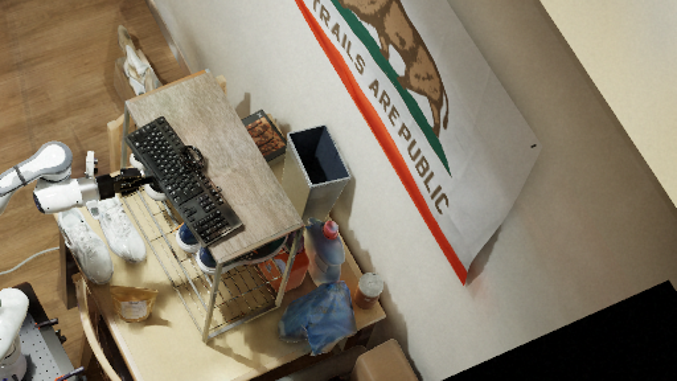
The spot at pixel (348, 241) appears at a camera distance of 5.21 m.
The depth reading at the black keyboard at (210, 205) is 4.43 m.
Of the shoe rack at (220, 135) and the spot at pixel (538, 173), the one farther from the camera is the shoe rack at (220, 135).
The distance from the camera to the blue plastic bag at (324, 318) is 4.91 m.
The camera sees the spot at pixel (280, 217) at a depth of 4.48 m.
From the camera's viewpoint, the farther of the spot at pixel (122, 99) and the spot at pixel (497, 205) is the spot at pixel (122, 99).
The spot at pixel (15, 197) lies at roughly 5.91 m from the camera.
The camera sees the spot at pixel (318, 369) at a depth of 5.02 m.
